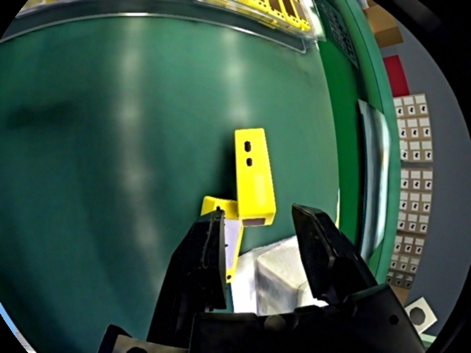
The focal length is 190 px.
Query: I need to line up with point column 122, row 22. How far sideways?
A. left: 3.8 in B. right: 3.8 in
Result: A
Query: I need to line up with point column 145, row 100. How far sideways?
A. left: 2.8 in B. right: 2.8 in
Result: A
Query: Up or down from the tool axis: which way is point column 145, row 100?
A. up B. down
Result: A
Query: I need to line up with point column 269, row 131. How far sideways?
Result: right: 0.8 in
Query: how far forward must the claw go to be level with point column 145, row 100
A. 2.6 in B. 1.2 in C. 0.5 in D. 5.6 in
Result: B
